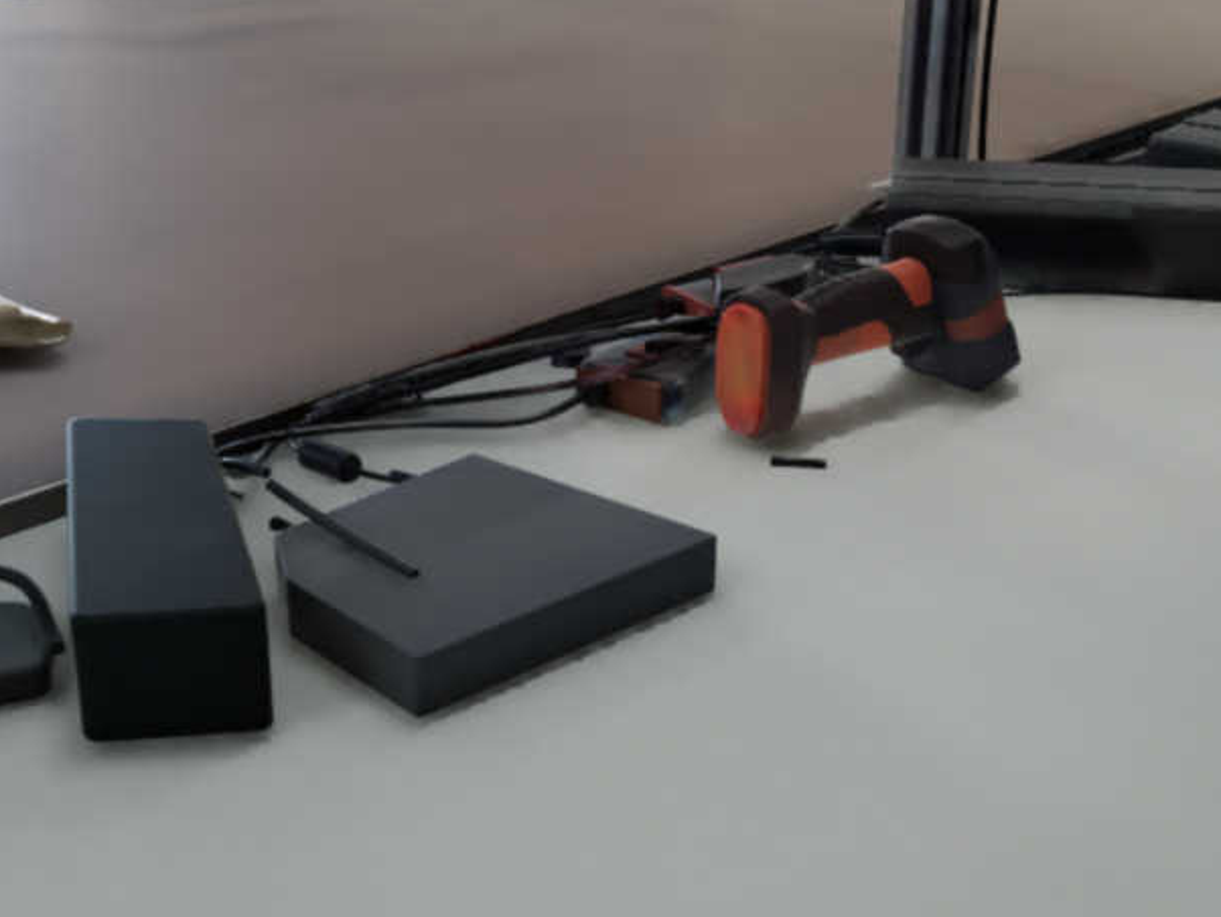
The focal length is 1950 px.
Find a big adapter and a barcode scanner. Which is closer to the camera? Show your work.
Big adapter: pixel (157, 654), depth: about 72.5 cm
Barcode scanner: pixel (946, 301), depth: about 106.6 cm
Depths: 72.5 < 106.6
Closer to the camera: big adapter
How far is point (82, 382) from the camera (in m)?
1.052
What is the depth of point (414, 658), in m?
0.750
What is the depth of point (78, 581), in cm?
74.2
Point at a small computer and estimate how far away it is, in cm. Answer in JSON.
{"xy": [424, 640], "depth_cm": 76.3}
